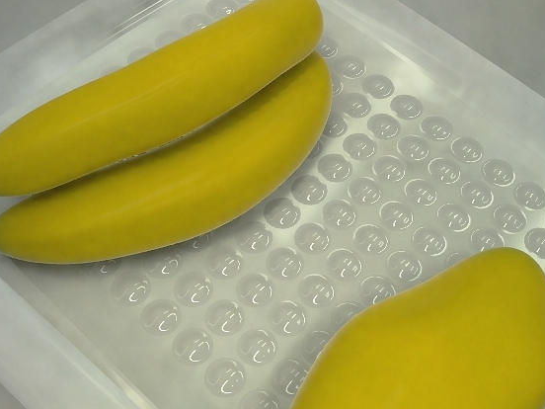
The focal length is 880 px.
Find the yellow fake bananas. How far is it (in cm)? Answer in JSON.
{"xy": [271, 89], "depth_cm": 35.9}
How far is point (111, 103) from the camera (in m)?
0.31
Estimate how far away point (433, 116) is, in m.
0.41
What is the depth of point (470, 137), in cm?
40.0
